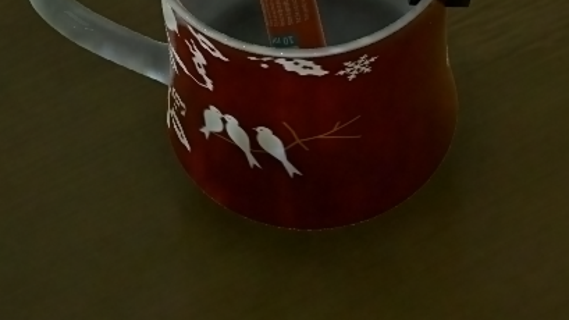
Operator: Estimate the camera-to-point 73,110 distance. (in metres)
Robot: Roughly 1.32 meters.
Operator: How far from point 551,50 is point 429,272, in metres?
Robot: Roughly 0.09 meters.
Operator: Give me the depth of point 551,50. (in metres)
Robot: Roughly 1.32 meters.
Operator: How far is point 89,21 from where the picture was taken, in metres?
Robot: Roughly 1.25 meters.
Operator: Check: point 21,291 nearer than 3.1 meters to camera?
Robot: Yes.
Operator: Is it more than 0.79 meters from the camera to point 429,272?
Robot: Yes.
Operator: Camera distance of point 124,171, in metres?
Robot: Roughly 1.30 meters.
